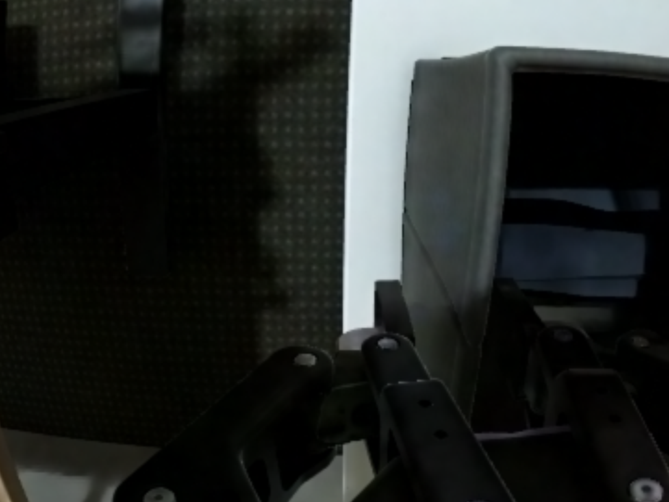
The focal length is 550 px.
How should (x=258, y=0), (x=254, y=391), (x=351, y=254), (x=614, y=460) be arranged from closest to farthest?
(x=614, y=460), (x=254, y=391), (x=351, y=254), (x=258, y=0)

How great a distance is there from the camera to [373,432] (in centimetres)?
12.1

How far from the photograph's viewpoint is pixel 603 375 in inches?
3.76

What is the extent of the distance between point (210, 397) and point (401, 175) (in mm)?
1102

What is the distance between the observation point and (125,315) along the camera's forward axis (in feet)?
3.836

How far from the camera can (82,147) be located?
645mm

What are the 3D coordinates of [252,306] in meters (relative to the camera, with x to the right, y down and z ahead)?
(-0.173, 0.117, 1.155)

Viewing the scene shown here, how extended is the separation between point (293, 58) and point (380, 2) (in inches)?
31.63

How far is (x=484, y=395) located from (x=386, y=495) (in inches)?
6.25

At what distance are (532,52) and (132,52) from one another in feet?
3.047

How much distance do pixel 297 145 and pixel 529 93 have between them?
832 mm

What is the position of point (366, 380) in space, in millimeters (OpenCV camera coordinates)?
(7, 28, 119)

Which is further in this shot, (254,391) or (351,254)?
(351,254)

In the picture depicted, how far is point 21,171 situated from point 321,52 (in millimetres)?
628

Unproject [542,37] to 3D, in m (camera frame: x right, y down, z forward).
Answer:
(0.094, -0.098, 0.227)

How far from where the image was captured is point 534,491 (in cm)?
7.8

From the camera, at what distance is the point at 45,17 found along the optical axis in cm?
95.3

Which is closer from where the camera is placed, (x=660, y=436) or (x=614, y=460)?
(x=614, y=460)

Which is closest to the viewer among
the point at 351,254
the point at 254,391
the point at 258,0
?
the point at 254,391

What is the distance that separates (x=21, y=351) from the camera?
1211 mm

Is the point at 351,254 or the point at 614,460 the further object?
the point at 351,254

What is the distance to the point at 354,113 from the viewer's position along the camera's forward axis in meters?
0.242

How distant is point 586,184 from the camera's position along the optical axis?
0.208 meters
